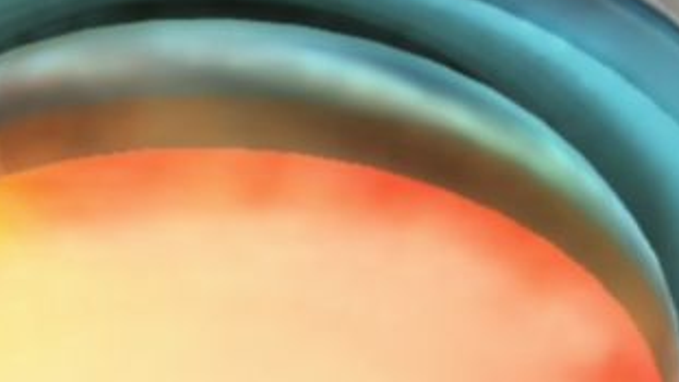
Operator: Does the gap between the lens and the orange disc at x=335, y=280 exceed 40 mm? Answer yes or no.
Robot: Yes.
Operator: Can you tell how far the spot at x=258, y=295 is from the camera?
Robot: Its depth is about 70 mm.
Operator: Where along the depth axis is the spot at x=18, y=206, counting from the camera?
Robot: Depth: 65 mm.
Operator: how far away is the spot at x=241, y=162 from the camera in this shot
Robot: I'd estimate 65 mm.
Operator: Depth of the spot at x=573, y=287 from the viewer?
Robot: 73 mm from the camera.
